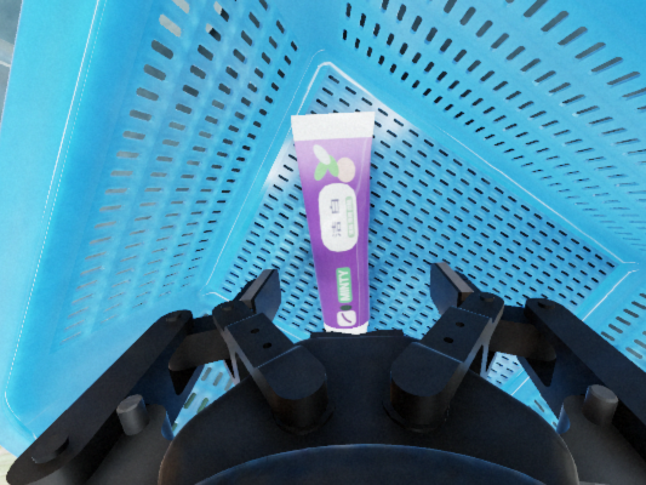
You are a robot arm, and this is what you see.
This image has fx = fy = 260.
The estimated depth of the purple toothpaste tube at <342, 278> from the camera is 17.0 cm.
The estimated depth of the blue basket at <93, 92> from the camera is 7.9 cm.
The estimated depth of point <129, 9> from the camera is 7.5 cm.
